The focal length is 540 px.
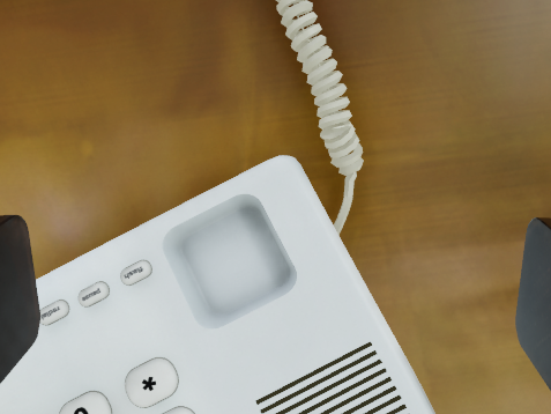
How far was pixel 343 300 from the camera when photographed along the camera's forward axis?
189 mm

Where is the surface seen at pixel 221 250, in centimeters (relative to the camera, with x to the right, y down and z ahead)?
(-2.1, 1.6, 20.7)

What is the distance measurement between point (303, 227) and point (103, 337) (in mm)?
84

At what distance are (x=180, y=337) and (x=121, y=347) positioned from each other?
0.073 feet

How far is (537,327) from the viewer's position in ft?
0.260

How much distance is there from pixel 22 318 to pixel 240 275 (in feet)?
0.404

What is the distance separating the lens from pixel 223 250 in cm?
20.7

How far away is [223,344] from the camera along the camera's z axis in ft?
0.638

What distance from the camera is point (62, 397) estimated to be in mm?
202

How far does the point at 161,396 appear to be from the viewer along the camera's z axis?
0.194 m

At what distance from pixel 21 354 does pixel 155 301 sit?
0.115 m

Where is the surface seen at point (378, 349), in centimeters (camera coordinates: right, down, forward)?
(3.6, 4.9, 18.7)

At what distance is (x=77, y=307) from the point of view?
0.204 metres

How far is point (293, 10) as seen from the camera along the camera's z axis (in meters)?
0.192

